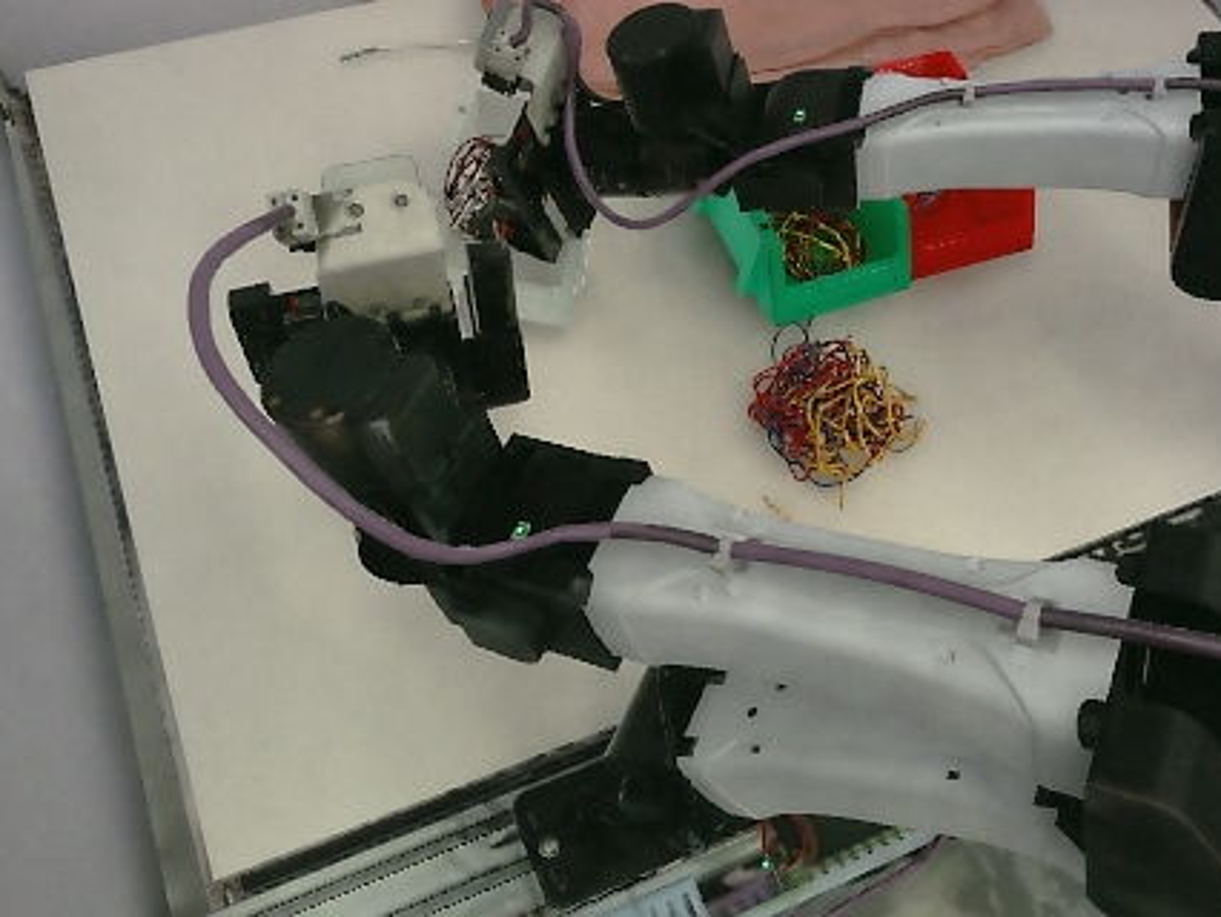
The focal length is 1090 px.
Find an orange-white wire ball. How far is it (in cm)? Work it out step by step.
Pixel: (454, 202)
Edge pixels: (458, 236), (478, 137)
Size in pixels = sqrt((478 - 458)**2 + (236 - 137)**2) = 101 px
Actual size ~ 7.2 cm
Distance from the camera = focal length * actual size / size in pixels = 1090 * 7.2 / 101 = 77.7 cm
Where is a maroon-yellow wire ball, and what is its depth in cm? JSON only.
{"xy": [801, 256], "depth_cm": 89.2}
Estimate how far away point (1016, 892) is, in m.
0.67
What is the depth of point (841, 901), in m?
0.66
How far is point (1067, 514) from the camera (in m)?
0.81
